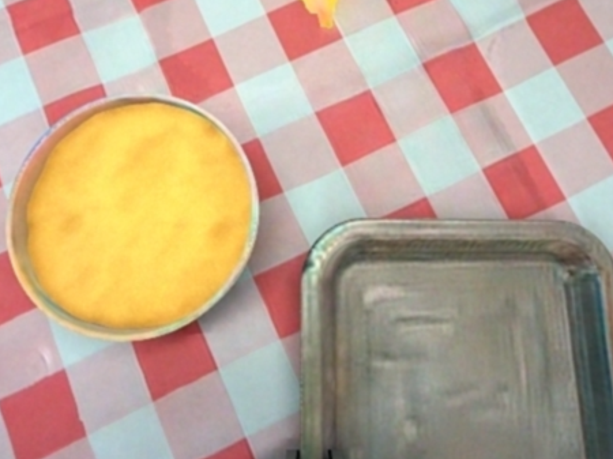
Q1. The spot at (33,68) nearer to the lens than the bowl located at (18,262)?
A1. nope

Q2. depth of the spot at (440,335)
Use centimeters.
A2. 18.7cm

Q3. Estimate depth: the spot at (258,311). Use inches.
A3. 7.9in

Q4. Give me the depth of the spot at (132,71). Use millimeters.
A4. 214mm

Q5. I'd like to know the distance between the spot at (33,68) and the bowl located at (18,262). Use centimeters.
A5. 14.6cm

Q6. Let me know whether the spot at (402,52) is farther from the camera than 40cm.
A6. nope

